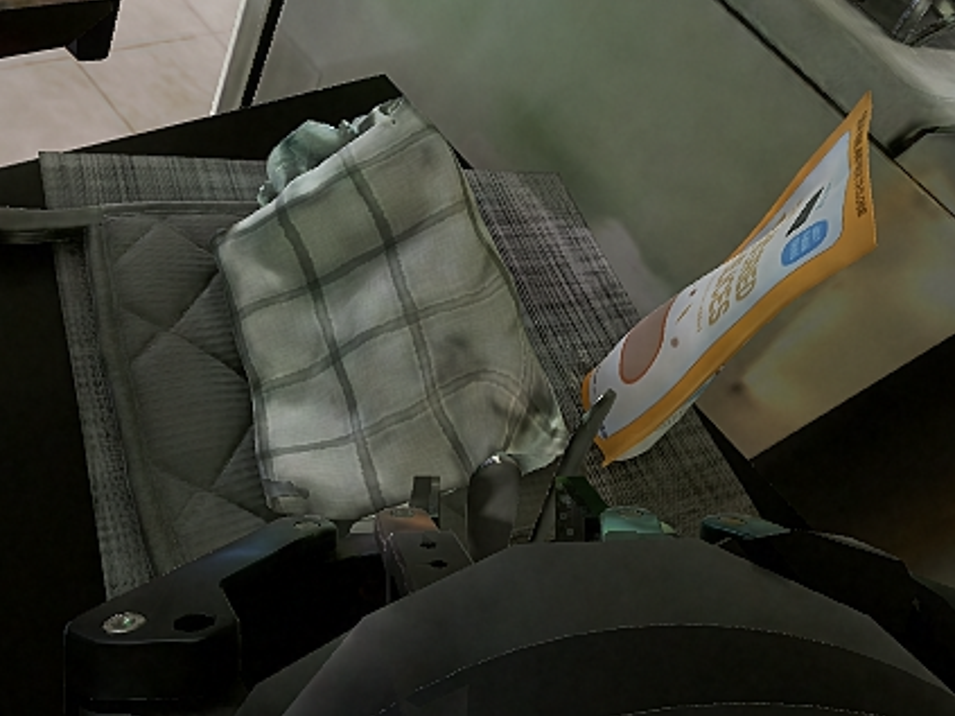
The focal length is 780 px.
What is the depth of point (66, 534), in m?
0.288
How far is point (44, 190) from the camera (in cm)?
37.0
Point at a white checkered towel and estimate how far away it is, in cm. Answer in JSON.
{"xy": [362, 301], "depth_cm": 32.6}
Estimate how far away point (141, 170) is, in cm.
39.9
